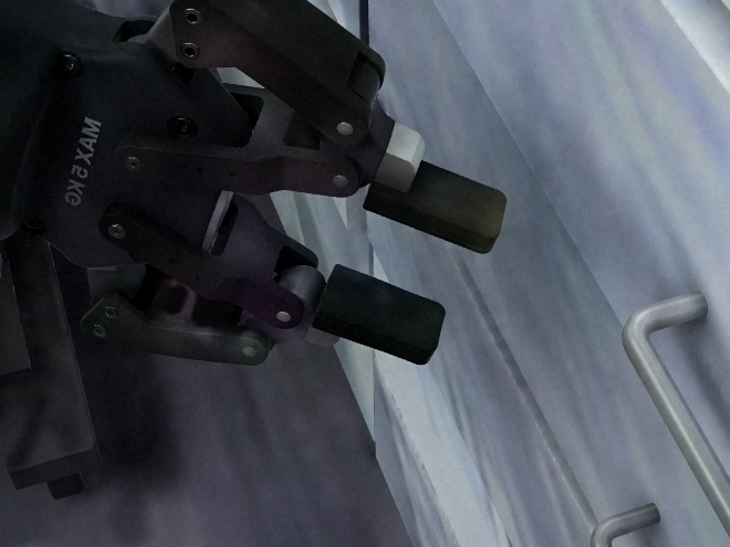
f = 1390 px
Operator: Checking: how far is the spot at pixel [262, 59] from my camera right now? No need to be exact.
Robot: 35 centimeters
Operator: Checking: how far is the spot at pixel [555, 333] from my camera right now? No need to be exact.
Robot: 59 centimeters
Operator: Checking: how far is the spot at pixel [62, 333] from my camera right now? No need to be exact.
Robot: 120 centimeters
